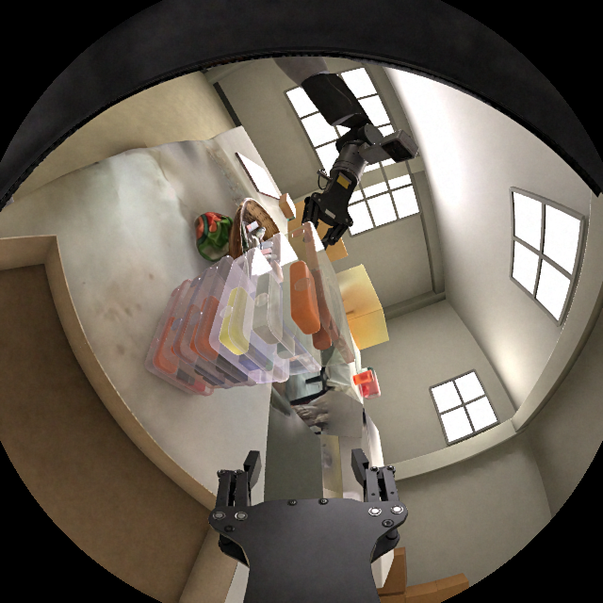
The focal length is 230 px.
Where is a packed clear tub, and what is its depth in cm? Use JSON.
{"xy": [311, 313], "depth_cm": 18.4}
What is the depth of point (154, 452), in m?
0.17
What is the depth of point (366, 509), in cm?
7.1
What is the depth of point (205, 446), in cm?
28.0
